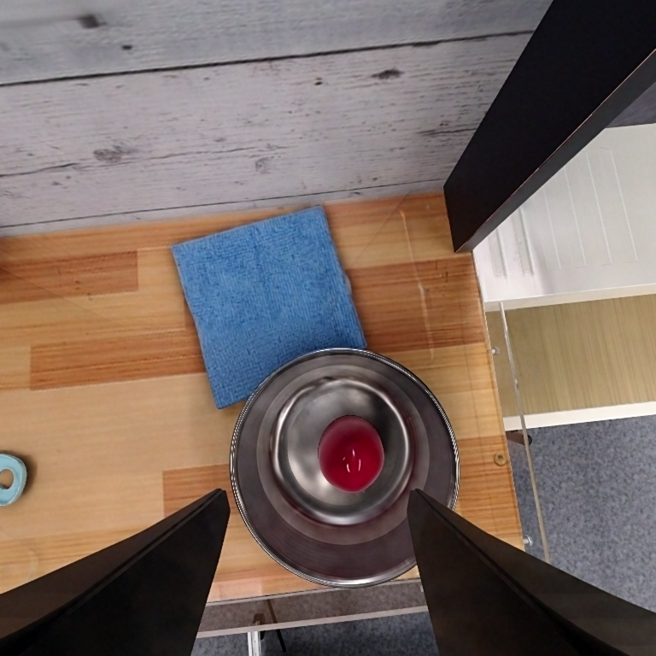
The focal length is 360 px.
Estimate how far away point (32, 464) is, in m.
0.23
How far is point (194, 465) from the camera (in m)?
0.23
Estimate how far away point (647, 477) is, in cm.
79.5
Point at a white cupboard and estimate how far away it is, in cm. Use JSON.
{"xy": [553, 418], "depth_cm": 34.4}
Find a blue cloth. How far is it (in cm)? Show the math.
Position in the image: (246, 278)
Edges: (195, 327), (350, 282)
Span in the image = √((350 − 195)² + (327 − 282)²) = 161 px
True span ≈ 10.3 cm
Depth = focal length × true span ÷ span in the image = 360 × 10.3 ÷ 161 = 23.0 cm
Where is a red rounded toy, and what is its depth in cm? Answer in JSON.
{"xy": [354, 436], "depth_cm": 19.4}
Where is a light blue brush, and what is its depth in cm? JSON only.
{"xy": [17, 463], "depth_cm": 22.5}
